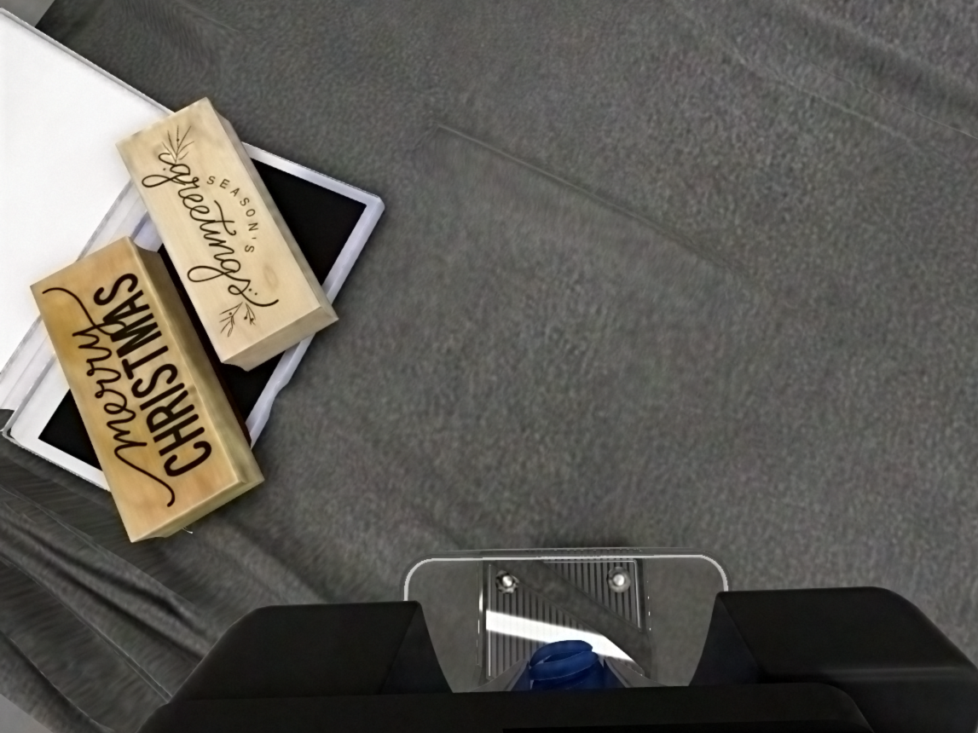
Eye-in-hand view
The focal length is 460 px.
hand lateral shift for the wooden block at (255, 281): Left 14.2 cm.
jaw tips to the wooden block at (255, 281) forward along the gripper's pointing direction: 11.1 cm.
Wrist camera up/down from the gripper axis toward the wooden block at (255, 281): Up.
